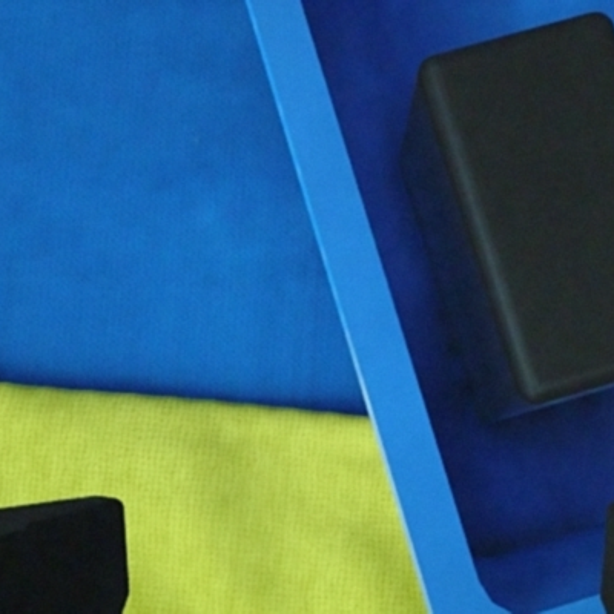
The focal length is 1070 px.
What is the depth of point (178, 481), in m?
0.30
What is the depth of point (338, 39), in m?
0.27
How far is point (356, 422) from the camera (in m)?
0.31
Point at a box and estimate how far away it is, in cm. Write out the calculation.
Pixel: (545, 290)
Opposite edges: (495, 38), (603, 389)
Size in pixels = √((603 − 495)² + (389 − 38)²) = 367 px
Actual size ≈ 6.9 cm
Distance from the camera = focal length × actual size ÷ size in pixels = 1070 × 6.9 ÷ 367 = 20.1 cm
